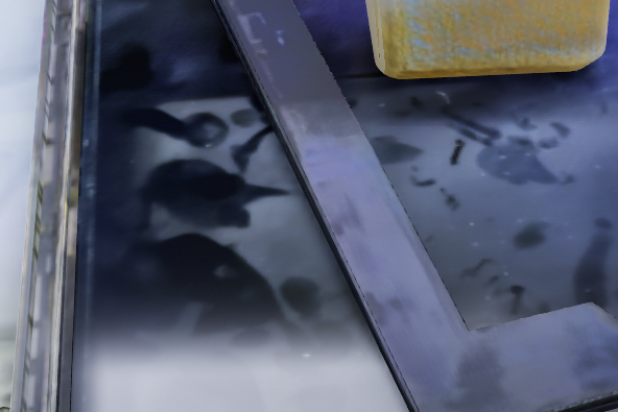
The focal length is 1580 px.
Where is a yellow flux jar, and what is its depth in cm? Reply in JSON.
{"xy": [449, 39], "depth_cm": 33.9}
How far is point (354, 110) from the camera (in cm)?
34.1
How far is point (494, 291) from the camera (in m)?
0.301
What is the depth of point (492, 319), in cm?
29.6
